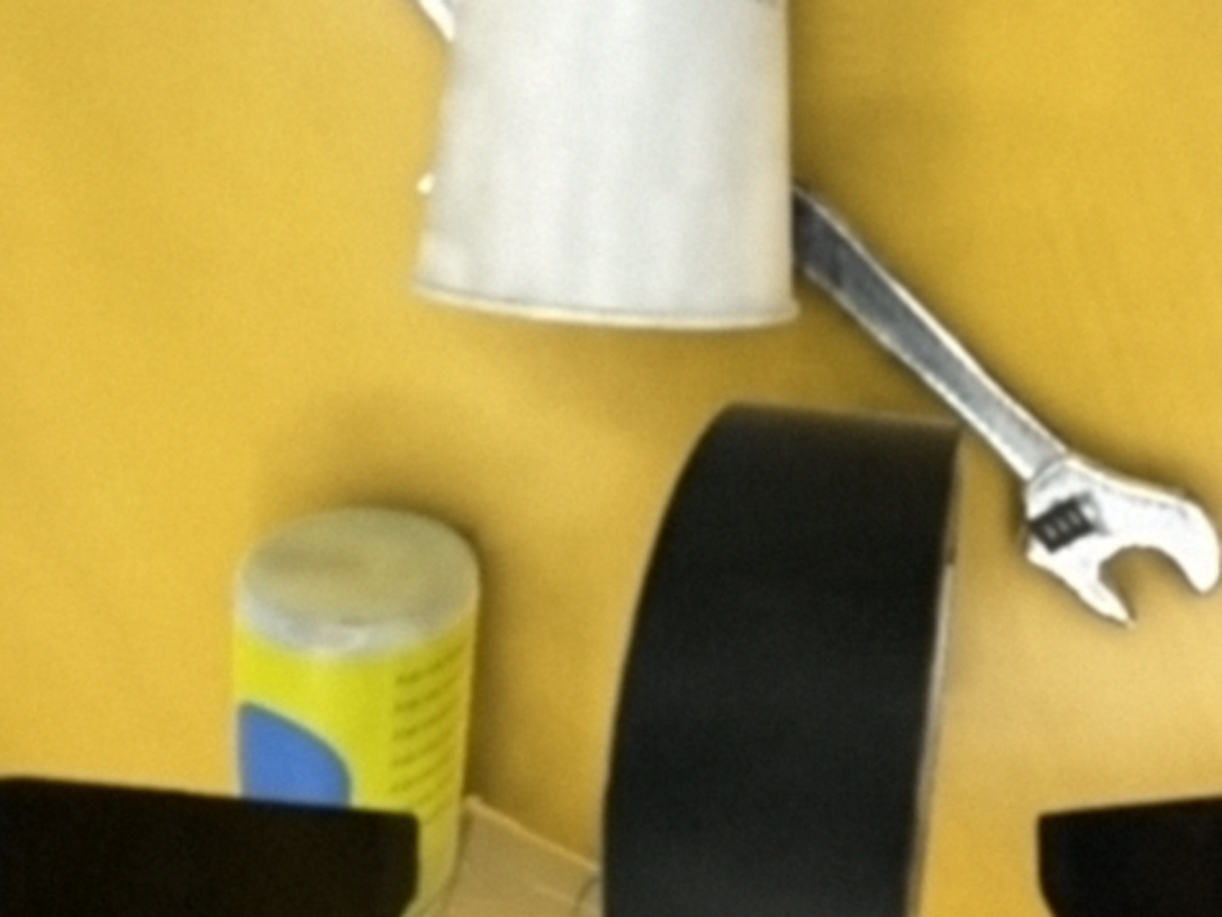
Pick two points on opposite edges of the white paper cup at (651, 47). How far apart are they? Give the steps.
Real span ~ 6.6 cm
Endpoints: (449, 47), (788, 47)
Span in pixels = 788 - 449 = 339 px
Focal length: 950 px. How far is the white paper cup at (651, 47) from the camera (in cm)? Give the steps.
Distance from the camera = focal length * real span / span in pixels = 950 * 6.6 / 339 = 18.5 cm
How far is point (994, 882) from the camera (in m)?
0.283
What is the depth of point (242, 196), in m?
0.286
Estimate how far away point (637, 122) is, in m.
0.172
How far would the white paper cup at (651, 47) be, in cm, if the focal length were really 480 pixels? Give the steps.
Distance from the camera = focal length * real span / span in pixels = 480 * 6.6 / 339 = 9.3 cm
